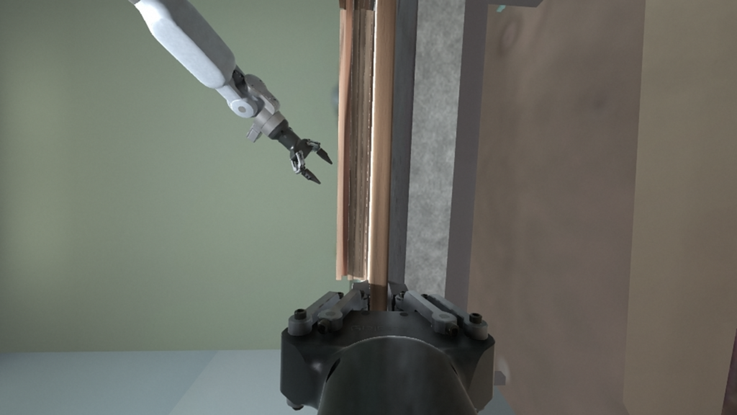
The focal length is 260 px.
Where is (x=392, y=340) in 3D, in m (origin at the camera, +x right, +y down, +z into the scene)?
(0.008, 0.043, 0.085)

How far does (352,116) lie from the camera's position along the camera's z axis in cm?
62.4

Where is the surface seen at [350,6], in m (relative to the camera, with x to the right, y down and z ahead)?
(-0.041, -0.446, 0.575)

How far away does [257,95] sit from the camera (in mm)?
655

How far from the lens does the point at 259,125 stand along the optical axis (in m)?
0.695

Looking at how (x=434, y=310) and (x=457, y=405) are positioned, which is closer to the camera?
(x=457, y=405)

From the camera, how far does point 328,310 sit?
0.122 meters

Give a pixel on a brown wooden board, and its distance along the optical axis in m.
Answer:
(378, 206), 0.192 m

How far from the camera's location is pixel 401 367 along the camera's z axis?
2.79 inches

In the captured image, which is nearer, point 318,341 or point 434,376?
point 434,376

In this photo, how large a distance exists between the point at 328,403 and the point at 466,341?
0.065m

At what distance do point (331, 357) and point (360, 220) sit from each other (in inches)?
21.97

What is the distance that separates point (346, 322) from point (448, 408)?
0.071 meters

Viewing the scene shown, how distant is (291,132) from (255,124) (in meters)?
0.094

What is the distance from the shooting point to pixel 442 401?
0.060 m

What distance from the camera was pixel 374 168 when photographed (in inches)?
7.53

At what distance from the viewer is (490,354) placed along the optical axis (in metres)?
0.106

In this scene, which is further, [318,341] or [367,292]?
[367,292]
